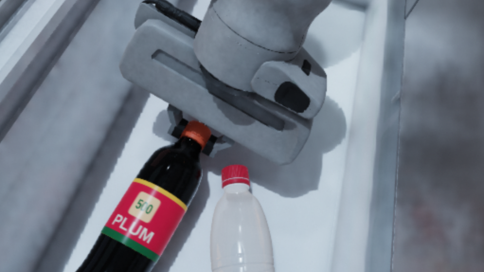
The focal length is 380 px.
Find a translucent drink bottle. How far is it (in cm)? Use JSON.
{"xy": [238, 271], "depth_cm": 35.3}
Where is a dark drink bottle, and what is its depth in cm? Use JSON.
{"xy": [120, 255], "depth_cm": 34.1}
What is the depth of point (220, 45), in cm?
30.8
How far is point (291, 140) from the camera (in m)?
0.37
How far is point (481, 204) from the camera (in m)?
0.14
